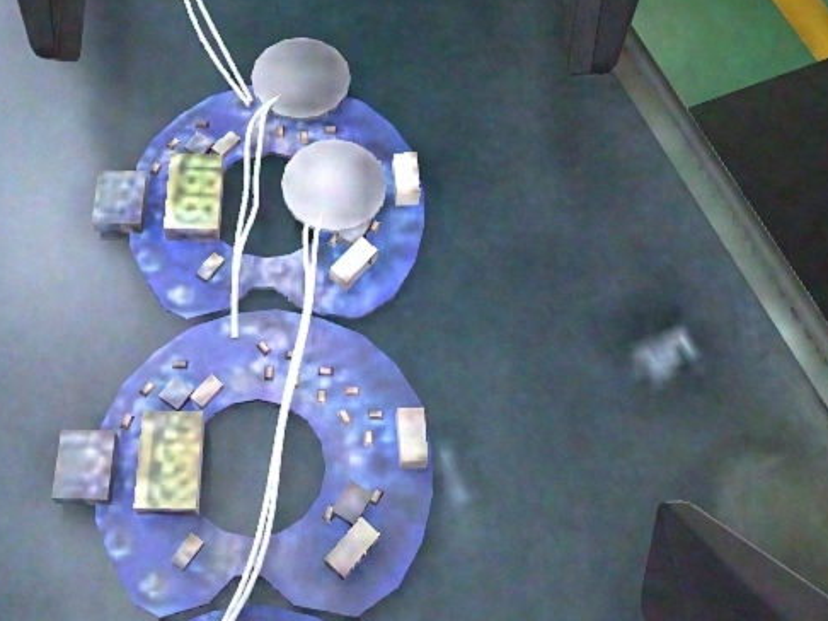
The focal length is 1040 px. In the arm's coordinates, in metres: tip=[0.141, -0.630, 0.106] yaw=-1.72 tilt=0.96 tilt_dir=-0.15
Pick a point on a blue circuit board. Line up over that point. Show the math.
Blue circuit board: pixel (143, 514)
Where the gripper would land: (308, 602)
Gap right in the image ≈ -0.023 m
Gap up in the image ≈ 0.012 m
Image right, in the arm's axes = (cos(yaw), sin(yaw)) = (cos(-1.72), sin(-1.72)) = (-0.149, -0.989)
Image up, in the arm's axes = (-sin(yaw), cos(yaw)) = (0.989, -0.149)
Move = gap right × image right + gap up × image up = -0.023 × (-0.149, -0.989) + 0.012 × (0.989, -0.149) = (0.015, 0.021) m
New position = tip + move = (0.141, -0.630) + (0.015, 0.021) = (0.156, -0.609) m
Length of the move = √(0.015² + 0.021²) = 0.026 m
Lined up before the move (within 0.02 m)? 0.026 ≥ 0.02, so no
